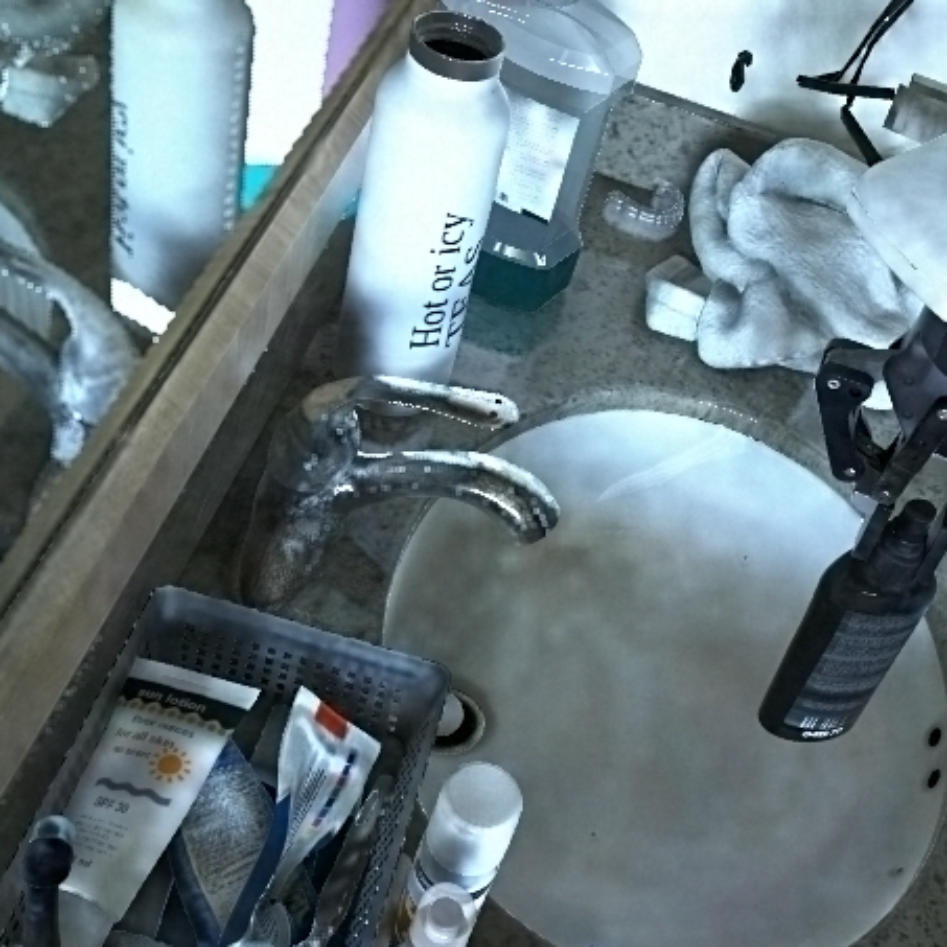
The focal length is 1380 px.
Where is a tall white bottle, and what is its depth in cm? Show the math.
Pixel: (404, 224)
Edges: (361, 189), (490, 211)
Size in pixels = sqrt((490 - 361)**2 + (211 - 189)**2) = 131 px
Real size ~ 7.1 cm
Depth = focal length * real size / size in pixels = 1380 * 7.1 / 131 = 74.8 cm
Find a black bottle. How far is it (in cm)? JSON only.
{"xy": [853, 642], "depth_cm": 66.3}
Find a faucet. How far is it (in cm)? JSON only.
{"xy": [285, 534], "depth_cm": 76.3}
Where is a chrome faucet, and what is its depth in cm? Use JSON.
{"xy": [310, 463], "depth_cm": 74.1}
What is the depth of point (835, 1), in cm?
99.9
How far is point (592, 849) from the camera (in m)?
0.860
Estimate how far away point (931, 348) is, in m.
0.536
